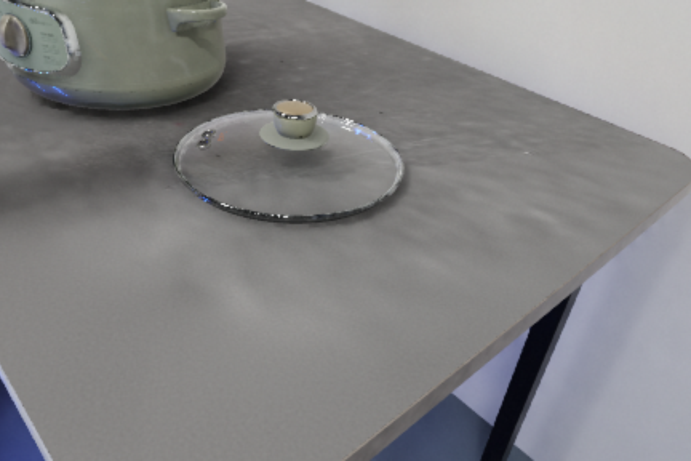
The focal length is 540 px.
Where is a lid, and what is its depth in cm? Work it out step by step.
Position in the image: (352, 165)
Edges: (173, 161), (403, 161)
Size in pixels = 403 − 173 = 230 px
Physical size ≈ 23.4 cm
Distance = focal length × physical size / size in pixels = 540 × 23.4 / 230 = 54.9 cm
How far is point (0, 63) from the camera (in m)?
0.71
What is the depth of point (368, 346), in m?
0.38
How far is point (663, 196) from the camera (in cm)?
62.9
